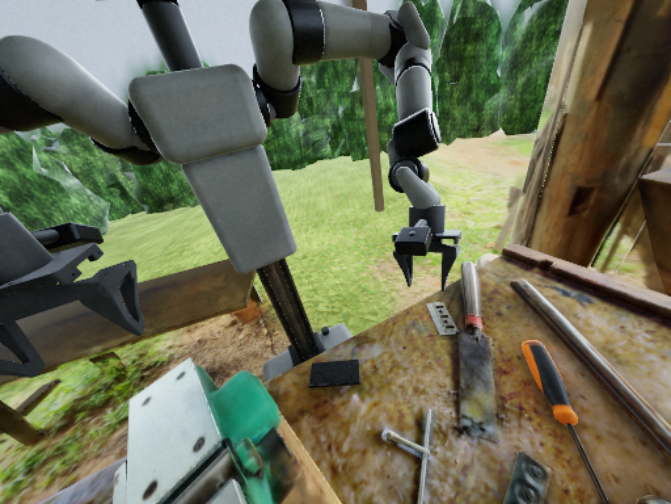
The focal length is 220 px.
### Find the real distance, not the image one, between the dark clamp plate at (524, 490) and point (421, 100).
0.516 metres

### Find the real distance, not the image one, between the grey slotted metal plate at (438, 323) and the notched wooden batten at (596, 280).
0.313 metres

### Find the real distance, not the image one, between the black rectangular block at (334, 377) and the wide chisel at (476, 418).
0.209 metres

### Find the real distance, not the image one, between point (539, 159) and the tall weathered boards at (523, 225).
0.303 metres

